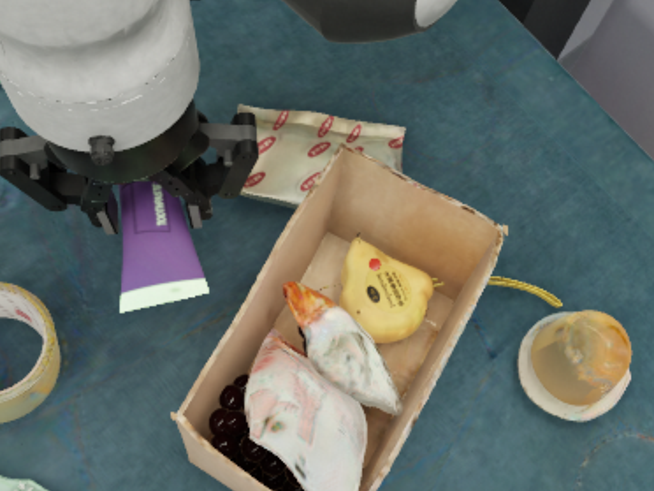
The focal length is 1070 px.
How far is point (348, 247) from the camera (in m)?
0.883
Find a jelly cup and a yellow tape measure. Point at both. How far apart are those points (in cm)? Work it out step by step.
Jelly cup: pixel (581, 379), depth ≈ 82.2 cm
Yellow tape measure: pixel (373, 298), depth ≈ 83.0 cm
Offset across the image ≈ 17.1 cm
Depth offset = 83.0 - 82.2 = 0.8 cm
Straight-line distance = sqrt(offset across the image^2 + depth offset^2) = sqrt(17.1^2 + 0.8^2) = 17.1 cm
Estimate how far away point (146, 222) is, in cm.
63.8
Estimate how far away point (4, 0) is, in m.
0.375
